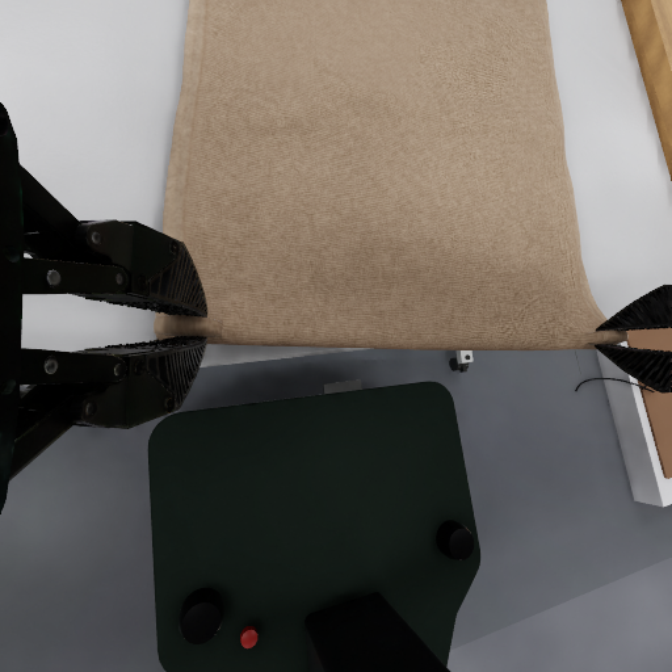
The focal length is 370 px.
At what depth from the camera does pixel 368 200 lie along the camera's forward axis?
26.6cm

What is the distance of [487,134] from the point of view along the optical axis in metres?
0.31

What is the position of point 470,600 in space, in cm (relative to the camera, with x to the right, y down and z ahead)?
(38.3, 75.3, 106.5)

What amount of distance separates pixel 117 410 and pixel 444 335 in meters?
0.21

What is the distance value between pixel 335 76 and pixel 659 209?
0.36 m

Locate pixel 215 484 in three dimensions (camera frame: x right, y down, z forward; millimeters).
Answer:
(-205, 255, 640)

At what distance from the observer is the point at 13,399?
69mm

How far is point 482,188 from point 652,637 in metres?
1.71

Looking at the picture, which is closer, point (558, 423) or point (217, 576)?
point (217, 576)

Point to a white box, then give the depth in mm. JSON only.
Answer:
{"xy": [641, 442], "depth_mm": 1271}

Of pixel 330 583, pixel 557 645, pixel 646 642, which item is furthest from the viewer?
pixel 646 642

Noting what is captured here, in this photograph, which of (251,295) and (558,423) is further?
(558,423)

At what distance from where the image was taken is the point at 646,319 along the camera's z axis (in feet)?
0.86

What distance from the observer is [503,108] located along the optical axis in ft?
1.06

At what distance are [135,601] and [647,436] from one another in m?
1.58

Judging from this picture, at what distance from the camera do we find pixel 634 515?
1301 millimetres

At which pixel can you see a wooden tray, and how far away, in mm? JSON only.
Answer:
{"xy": [649, 79], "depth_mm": 413}

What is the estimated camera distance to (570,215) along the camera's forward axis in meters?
0.33

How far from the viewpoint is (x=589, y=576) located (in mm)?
1199
